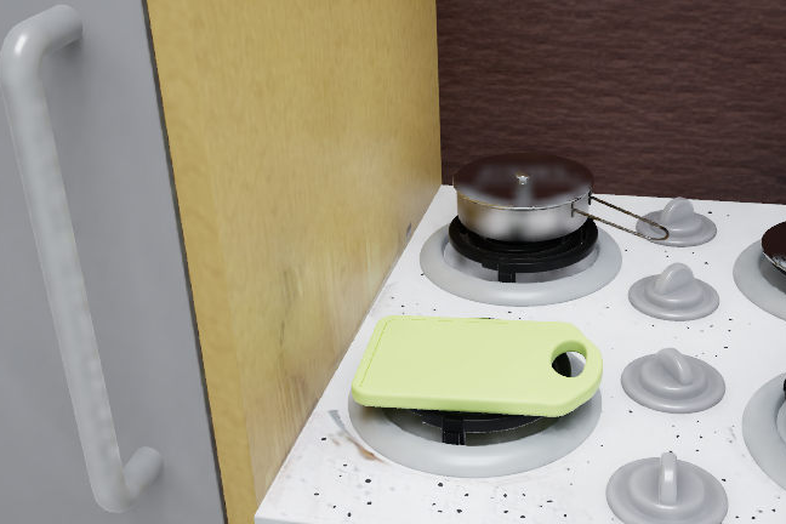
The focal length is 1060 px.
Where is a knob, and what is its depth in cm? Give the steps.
Pixel: (699, 386)
Opposite edges: (628, 364), (717, 402)
Apparent size = √((717 − 628)² + (402 − 364)²) = 97 px
Physical size ≈ 5.2 cm
Depth = focal length × physical size / apparent size = 1060 × 5.2 / 97 = 56.8 cm
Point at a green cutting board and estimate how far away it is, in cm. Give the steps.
Pixel: (474, 375)
Opposite edges: (360, 360), (602, 371)
Apparent size = √((602 − 360)² + (371 − 360)²) = 242 px
Physical size ≈ 11.9 cm
Depth = focal length × physical size / apparent size = 1060 × 11.9 / 242 = 52.1 cm
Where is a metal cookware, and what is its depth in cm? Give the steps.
Pixel: (544, 180)
Opposite edges: (452, 181), (594, 181)
Apparent size = 594 − 452 = 142 px
Physical size ≈ 9.0 cm
Depth = focal length × physical size / apparent size = 1060 × 9.0 / 142 = 67.2 cm
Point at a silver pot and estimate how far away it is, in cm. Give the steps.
Pixel: (536, 227)
Opposite edges: (458, 216), (637, 215)
Apparent size = √((637 − 458)² + (216 − 215)²) = 179 px
Physical size ≈ 11.1 cm
Depth = focal length × physical size / apparent size = 1060 × 11.1 / 179 = 65.7 cm
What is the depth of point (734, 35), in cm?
70.2
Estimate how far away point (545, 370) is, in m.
0.518
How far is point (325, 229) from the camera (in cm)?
54.5
